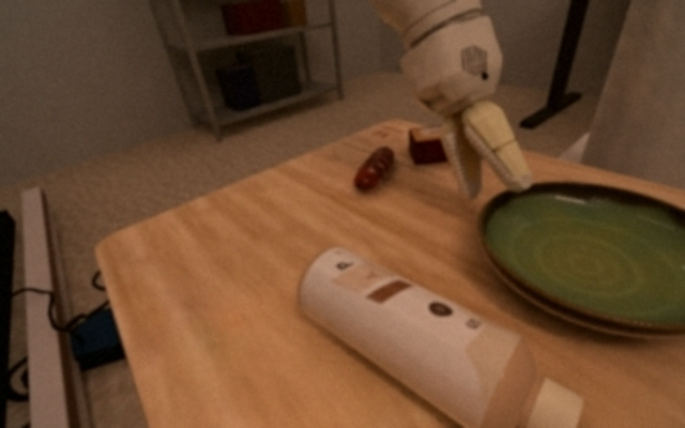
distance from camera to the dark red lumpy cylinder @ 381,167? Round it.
Approximately 20 inches

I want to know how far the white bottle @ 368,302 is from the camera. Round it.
Approximately 10 inches

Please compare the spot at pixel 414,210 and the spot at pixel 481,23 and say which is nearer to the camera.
The spot at pixel 481,23

